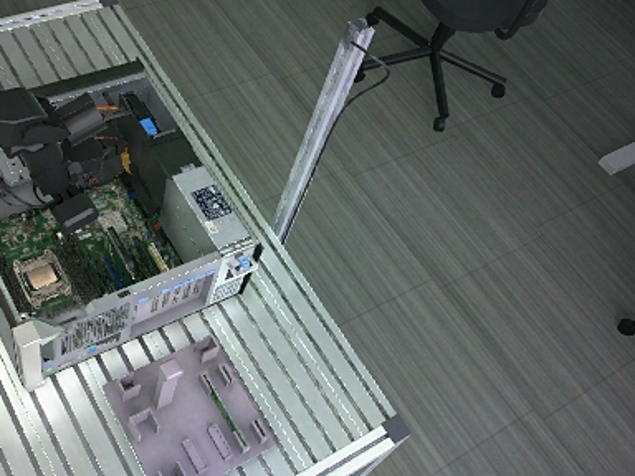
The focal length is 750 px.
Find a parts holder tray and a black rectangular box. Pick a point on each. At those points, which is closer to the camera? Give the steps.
Parts holder tray: at (174, 443), depth ≈ 119.9 cm
Black rectangular box: at (141, 118), depth ≈ 136.1 cm
Comparison: 119.9 < 136.1
Answer: parts holder tray
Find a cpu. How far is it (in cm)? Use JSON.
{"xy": [43, 280], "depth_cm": 128.9}
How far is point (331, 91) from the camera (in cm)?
118.6
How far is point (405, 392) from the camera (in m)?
2.221
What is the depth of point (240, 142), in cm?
264.3
